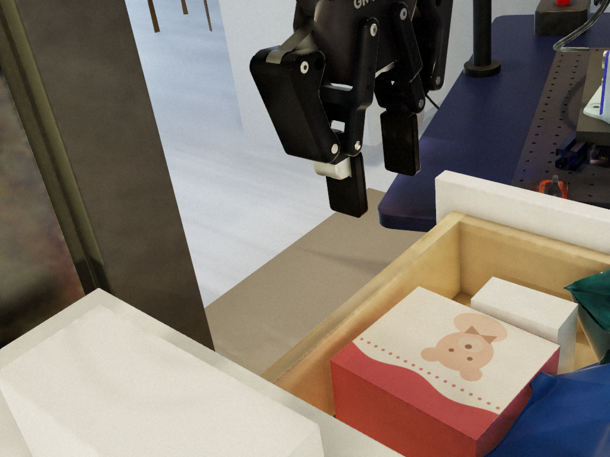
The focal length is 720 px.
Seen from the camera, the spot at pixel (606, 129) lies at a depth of 83 cm.
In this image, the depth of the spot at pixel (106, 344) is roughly 31 cm.
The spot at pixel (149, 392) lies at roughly 28 cm from the camera.
